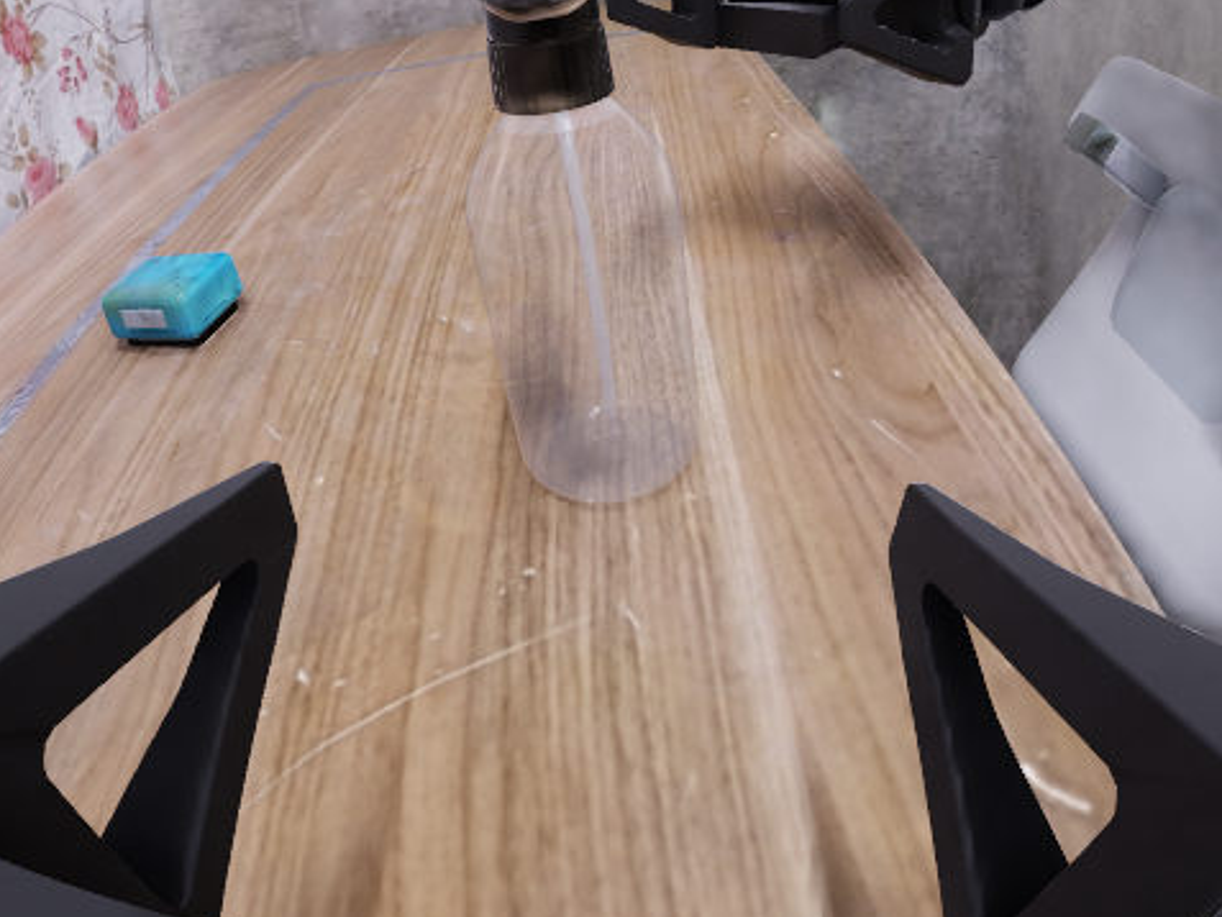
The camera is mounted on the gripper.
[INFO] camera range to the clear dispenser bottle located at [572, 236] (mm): 202
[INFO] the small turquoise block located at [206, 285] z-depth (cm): 37.2
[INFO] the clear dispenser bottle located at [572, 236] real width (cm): 5.7
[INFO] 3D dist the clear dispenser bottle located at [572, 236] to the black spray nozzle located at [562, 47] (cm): 4.7
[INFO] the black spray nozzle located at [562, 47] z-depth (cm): 19.1
